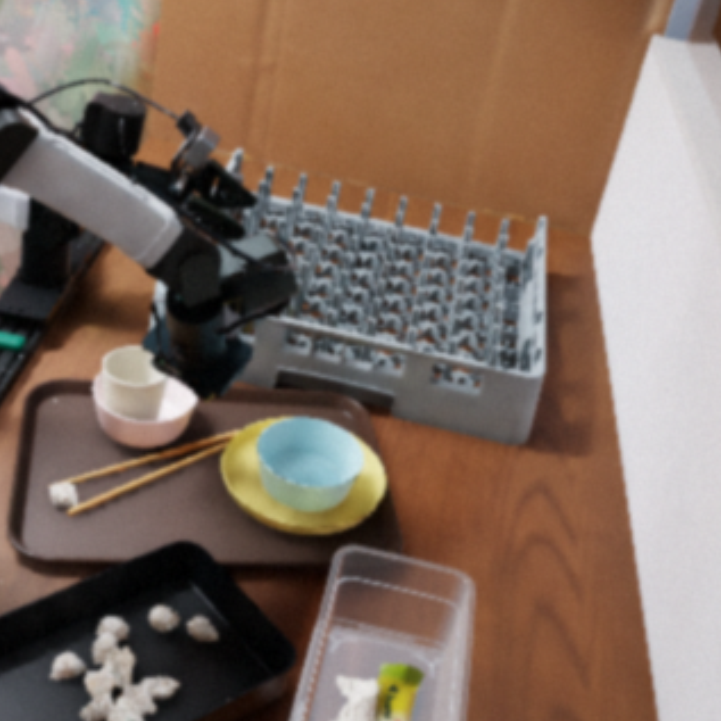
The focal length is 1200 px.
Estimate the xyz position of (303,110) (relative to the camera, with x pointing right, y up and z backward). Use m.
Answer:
(-0.096, 0.423, -1.991)

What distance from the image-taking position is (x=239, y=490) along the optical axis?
132.6cm

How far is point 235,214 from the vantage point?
1863 millimetres

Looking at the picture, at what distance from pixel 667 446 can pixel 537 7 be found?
2.741 feet

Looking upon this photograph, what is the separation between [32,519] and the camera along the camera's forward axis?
1.237m

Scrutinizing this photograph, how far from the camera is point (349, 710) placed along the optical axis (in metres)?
1.085

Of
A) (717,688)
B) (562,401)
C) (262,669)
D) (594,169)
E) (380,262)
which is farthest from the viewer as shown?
(594,169)

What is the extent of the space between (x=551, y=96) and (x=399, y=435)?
2.404 ft

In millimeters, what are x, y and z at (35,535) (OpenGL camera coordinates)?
(-328, -175, -1219)

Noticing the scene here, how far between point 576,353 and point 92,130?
745mm

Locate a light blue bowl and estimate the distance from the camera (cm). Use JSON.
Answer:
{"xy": [315, 456], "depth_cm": 138.8}

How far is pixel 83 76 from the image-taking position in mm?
2057

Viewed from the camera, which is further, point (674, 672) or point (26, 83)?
point (26, 83)

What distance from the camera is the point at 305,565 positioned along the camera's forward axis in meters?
1.234

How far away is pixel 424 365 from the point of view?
1.457 m

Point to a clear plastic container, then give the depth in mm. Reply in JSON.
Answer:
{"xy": [417, 606], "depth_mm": 1160}

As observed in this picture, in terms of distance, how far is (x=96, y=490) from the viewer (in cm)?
129.0

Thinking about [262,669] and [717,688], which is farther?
[262,669]

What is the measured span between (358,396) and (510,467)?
0.208 meters

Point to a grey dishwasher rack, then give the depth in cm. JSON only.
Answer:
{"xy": [431, 399], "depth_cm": 148.0}
